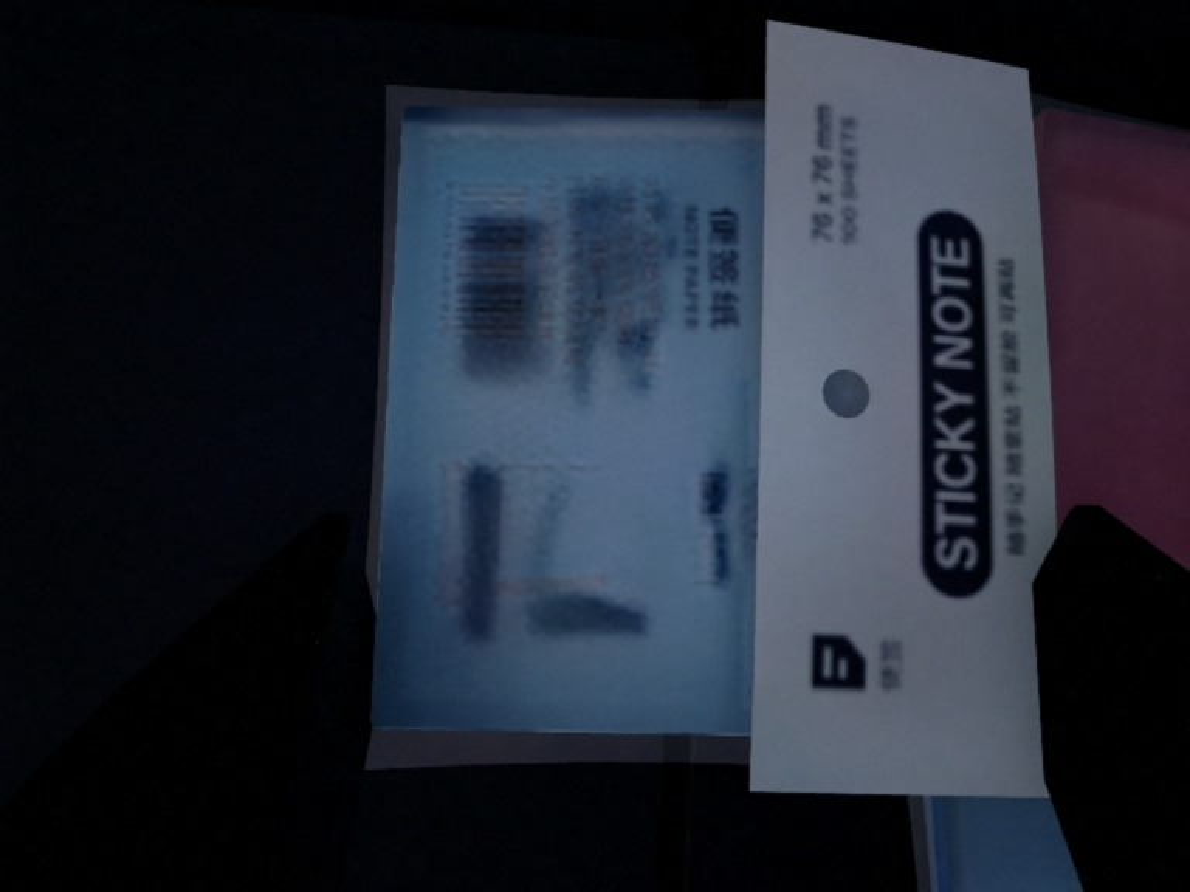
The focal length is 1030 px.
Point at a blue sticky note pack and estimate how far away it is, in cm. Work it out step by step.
Location: (711, 562)
Opposite edges: (376, 397), (1051, 413)
Size in the image = √((1051 - 376)² + (413 - 397)²) = 675 px
Actual size ≈ 8.0 cm
Depth = focal length · actual size / size in the image = 1030 · 8.0 / 675 = 12.2 cm
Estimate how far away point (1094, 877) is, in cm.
10.5
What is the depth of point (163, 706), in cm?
9.4
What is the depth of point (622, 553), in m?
0.121
